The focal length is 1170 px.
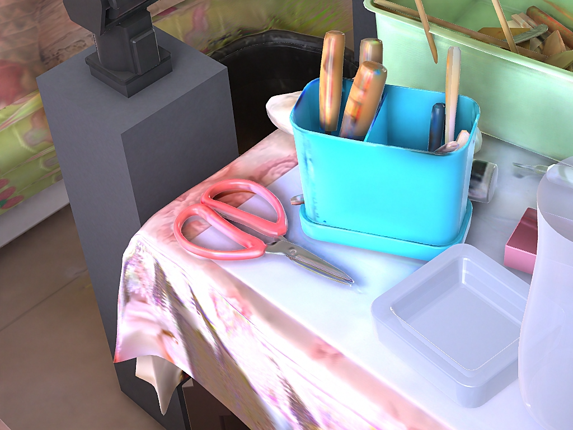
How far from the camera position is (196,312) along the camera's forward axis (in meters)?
1.084

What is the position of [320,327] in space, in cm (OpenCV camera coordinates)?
(2.9, 9.6, 100.2)

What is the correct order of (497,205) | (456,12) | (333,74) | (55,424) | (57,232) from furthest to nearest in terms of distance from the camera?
(57,232) → (55,424) → (456,12) → (497,205) → (333,74)

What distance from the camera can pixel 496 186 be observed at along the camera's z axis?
1.114 m

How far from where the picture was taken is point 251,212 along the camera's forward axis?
43.79 inches

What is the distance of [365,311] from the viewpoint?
101.1cm

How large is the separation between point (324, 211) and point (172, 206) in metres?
0.164

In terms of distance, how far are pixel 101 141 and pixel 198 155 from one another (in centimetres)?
10.9

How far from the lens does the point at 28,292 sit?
1700mm

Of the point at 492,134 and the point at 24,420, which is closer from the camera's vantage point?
the point at 492,134

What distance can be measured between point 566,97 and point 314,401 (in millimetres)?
364

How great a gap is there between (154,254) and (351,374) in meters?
0.241

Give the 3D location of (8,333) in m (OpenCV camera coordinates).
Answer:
(-0.393, 0.168, 1.644)

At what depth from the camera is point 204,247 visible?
3.553ft

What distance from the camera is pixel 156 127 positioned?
115.3cm

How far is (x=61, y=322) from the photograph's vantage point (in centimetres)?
165.3

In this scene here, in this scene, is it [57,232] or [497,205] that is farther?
[57,232]
